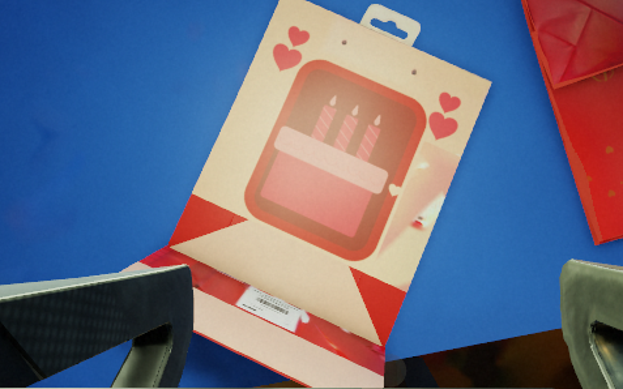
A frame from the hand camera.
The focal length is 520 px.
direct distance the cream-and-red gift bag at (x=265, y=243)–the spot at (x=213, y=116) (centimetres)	11
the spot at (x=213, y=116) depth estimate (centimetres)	44
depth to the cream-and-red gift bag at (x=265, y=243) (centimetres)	43
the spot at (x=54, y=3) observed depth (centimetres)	45
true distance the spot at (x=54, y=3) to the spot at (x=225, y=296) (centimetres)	29
